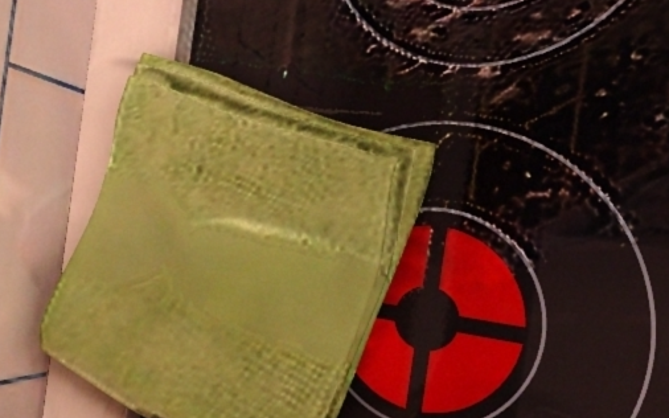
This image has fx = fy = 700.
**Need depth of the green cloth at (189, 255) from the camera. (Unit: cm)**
21 centimetres

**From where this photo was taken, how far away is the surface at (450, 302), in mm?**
188 millimetres

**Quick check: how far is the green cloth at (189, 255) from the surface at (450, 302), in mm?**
76 millimetres

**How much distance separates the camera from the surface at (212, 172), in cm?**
21 centimetres

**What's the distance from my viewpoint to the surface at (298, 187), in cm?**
20 centimetres

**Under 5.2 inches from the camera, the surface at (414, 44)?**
Nope

